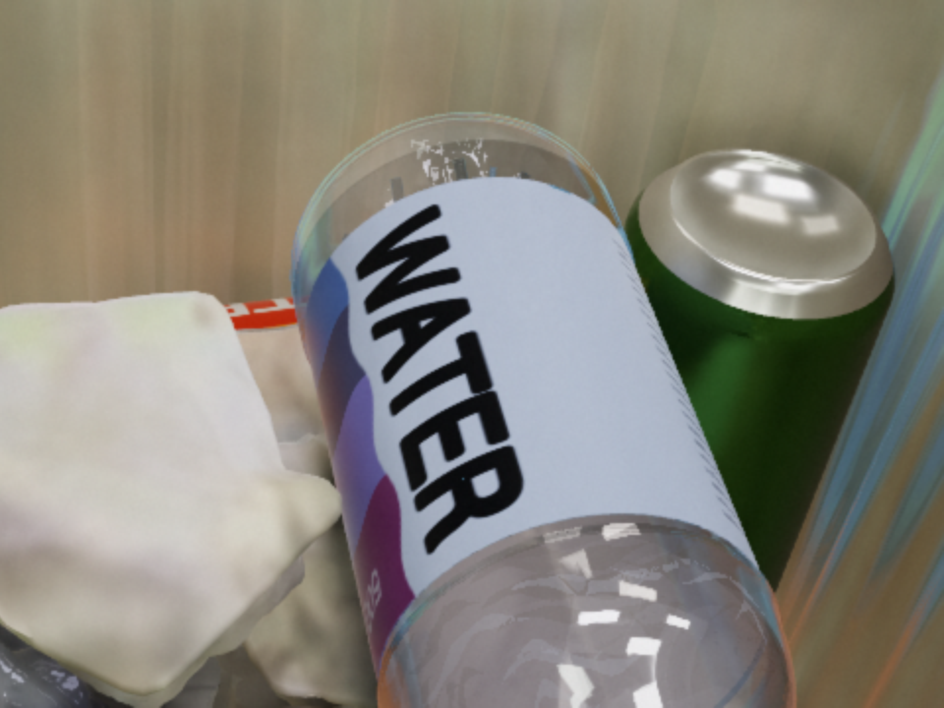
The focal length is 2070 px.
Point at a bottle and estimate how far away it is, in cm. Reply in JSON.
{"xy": [596, 472], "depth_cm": 31.8}
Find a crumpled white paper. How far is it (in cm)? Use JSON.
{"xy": [63, 445], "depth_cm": 32.9}
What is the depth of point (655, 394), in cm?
34.1
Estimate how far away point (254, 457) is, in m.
0.341
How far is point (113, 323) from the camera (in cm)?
34.8
